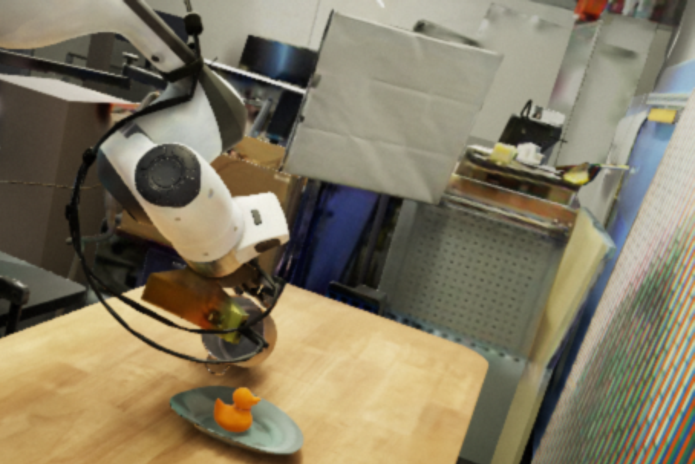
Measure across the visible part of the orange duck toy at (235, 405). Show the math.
Physical size: about 5.2 cm
Edge pixels: (228, 430), (242, 387)
Size in the image = sqrt((242 - 228)^2 + (430 - 387)^2) = 45 px
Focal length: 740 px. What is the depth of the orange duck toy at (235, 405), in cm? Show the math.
Distance = focal length * physical size / size in the image = 740 * 5.2 / 45 = 85.5 cm
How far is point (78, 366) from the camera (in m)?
0.964
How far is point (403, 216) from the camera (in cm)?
254.7
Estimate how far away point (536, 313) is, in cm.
245.3
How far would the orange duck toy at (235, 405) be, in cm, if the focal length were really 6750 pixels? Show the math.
Distance = focal length * physical size / size in the image = 6750 * 5.2 / 45 = 780.0 cm
